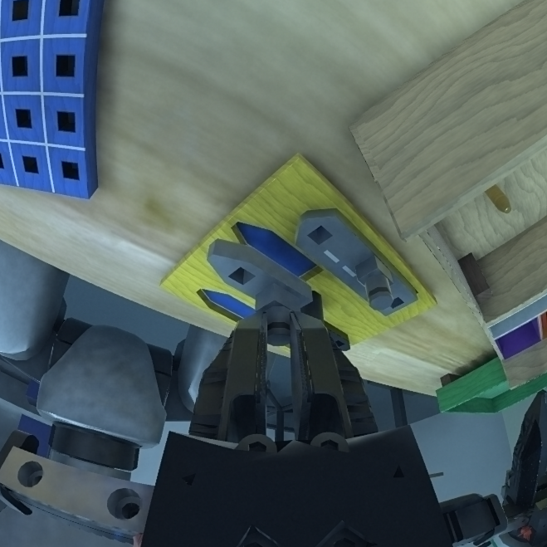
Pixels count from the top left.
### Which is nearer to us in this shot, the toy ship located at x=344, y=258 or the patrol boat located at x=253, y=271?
The patrol boat

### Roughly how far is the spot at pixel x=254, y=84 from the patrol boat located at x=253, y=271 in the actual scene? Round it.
7 centimeters

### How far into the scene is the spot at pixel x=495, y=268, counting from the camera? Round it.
14 centimeters

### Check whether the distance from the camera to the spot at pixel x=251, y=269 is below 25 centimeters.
Yes

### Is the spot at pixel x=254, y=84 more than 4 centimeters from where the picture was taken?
Yes

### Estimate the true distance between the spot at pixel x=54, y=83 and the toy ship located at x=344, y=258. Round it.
14 centimeters

